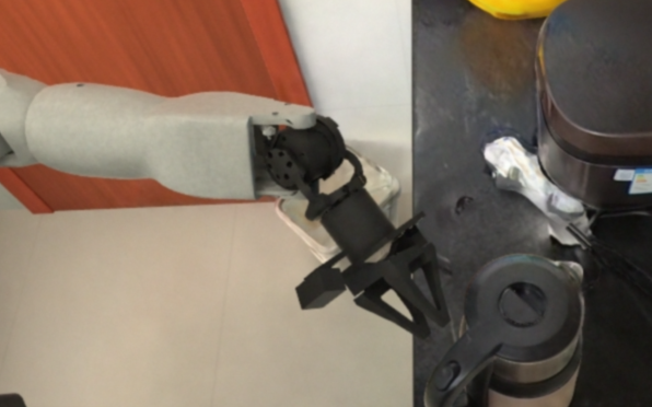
Find the distance between the black cord at [610, 249] and the camera.
110.6 cm
The white cloth at [513, 169] vs the electric kettle at [535, 350], which is nearer the lens?
the electric kettle
Which is farther from the spot the photo was taken from, the point at [354, 218] or the point at [21, 36]?
the point at [21, 36]
What depth does the camera see the point at [290, 314] at?
202.1 cm
The white cloth at [513, 169] is how far from the black cord at [610, 249]?
18.2 cm
Can you measure the point at [407, 96] to the electric kettle at [535, 350]?
101.5 cm
The point at [172, 114] and the point at [332, 25]: how much farther off is the second one?
77.0 cm
